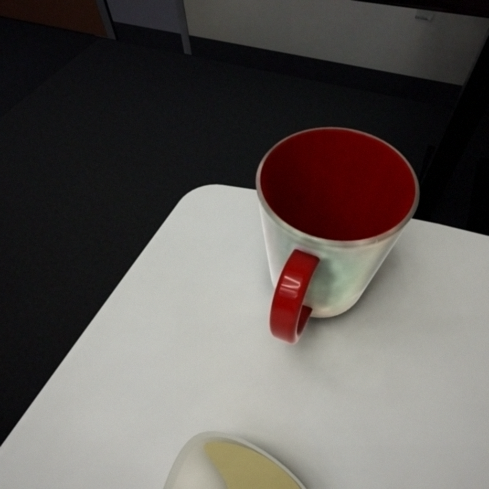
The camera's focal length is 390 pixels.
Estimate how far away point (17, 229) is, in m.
1.289
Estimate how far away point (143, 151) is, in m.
1.479
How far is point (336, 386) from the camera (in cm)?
26.2
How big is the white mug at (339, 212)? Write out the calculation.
Real size ≈ 12.2 cm
Edges: (331, 127), (349, 308)
Size in pixels = √((349 − 331)² + (308 − 127)²) = 182 px
